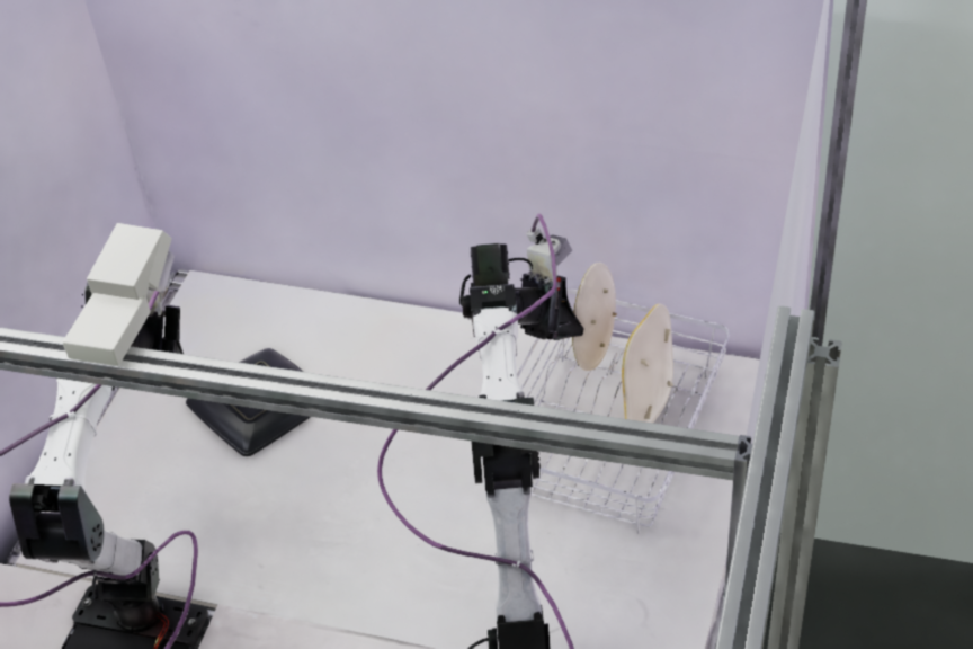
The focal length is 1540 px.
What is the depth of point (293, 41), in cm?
251.8
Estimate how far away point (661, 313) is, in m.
2.580
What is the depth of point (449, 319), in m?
2.851
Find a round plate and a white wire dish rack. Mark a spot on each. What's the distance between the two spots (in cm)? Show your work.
Round plate: pixel (598, 295), depth ≈ 251.7 cm
White wire dish rack: pixel (657, 507), depth ≈ 242.7 cm
Gap across the image ≈ 34.7 cm
Depth gap = 251.7 - 242.7 = 9.0 cm
Total distance = sqrt(gap across the image^2 + depth gap^2) = sqrt(34.7^2 + 9.0^2) = 35.8 cm
